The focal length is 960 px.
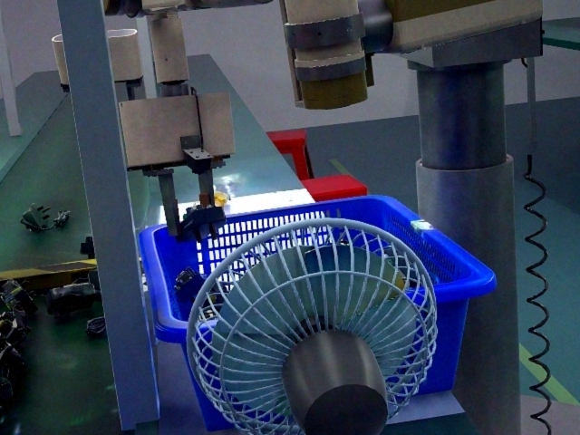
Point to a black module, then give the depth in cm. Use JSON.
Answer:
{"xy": [207, 225], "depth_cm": 122.3}

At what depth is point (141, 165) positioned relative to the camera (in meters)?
1.210

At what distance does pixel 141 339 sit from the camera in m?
1.097

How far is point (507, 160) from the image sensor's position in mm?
1538

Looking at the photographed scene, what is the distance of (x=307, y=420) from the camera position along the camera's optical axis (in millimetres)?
802

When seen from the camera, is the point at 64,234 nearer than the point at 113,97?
No

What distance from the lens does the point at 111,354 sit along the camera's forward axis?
1.097 m

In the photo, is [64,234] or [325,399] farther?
[64,234]

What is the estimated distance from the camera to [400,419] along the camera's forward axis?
1063mm

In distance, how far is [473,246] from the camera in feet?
4.941

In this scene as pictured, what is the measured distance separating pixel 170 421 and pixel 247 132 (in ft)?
6.527

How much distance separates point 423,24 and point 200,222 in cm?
40.3

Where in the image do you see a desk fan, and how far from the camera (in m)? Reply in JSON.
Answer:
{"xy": [325, 335], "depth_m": 0.846}

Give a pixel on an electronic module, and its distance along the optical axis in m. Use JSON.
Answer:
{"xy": [53, 300], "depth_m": 1.485}

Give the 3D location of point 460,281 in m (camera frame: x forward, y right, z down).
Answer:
(1.054, 0.189, 0.071)

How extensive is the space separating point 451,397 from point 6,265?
3.426 feet

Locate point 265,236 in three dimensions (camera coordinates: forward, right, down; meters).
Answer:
(0.867, -0.022, 0.017)

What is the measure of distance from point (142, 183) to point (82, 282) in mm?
888

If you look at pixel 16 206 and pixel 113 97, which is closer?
pixel 113 97

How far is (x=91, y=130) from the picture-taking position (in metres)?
1.033
